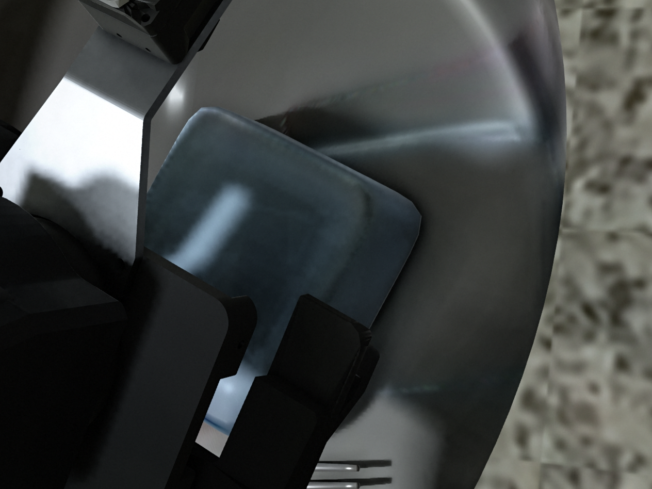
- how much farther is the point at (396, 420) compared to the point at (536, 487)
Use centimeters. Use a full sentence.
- The front-to-back separation from the point at (536, 487) back to the point at (396, 420) is 16.7 centimetres.
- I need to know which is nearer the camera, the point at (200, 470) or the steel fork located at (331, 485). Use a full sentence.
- Looking at the point at (200, 470) and the steel fork located at (331, 485), what sits nearer the lens is the point at (200, 470).
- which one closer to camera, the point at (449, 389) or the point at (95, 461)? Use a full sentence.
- The nearer to the camera, of the point at (449, 389) and the point at (95, 461), is the point at (95, 461).
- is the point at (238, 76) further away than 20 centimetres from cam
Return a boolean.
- True
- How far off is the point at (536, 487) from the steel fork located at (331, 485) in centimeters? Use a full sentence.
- A straight line from the steel fork located at (331, 485) to the point at (536, 487) would be 16.8 centimetres long.
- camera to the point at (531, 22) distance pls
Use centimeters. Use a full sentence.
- Seen from the camera, the point at (531, 22) lies at a depth of 39.0 centimetres.
